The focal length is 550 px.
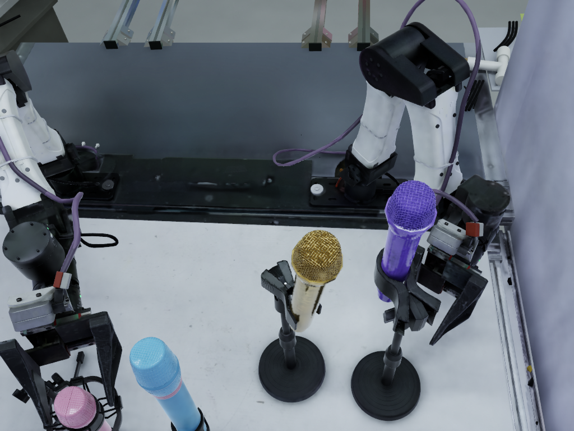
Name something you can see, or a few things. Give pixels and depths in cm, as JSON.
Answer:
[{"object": "pink microphone", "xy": [78, 405], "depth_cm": 65.5}, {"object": "light blue microphone", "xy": [150, 354], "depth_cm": 54.5}, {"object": "purple microphone", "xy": [402, 207], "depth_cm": 52.1}, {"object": "gold microphone", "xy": [313, 250], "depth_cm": 50.7}]

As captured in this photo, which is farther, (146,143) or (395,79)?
(146,143)

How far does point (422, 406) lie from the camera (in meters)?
0.877

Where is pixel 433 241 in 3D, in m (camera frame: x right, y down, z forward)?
(0.199, 0.035, 0.752)

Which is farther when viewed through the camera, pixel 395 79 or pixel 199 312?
pixel 199 312

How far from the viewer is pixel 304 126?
124.8cm

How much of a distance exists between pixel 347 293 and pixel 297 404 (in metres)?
0.219

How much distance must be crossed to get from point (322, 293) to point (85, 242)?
1.336ft

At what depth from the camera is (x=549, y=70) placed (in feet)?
3.023

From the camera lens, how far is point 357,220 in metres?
1.106

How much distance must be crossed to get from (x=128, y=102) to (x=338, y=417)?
0.876 m

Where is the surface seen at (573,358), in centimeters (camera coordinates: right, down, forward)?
(40.7, 20.3, 78.8)

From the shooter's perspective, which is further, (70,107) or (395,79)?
(70,107)

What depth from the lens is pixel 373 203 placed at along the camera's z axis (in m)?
1.100

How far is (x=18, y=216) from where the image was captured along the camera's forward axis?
0.749 m

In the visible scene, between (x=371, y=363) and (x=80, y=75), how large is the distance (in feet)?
3.339

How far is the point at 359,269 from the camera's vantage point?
40.45 inches

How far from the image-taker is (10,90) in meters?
0.773
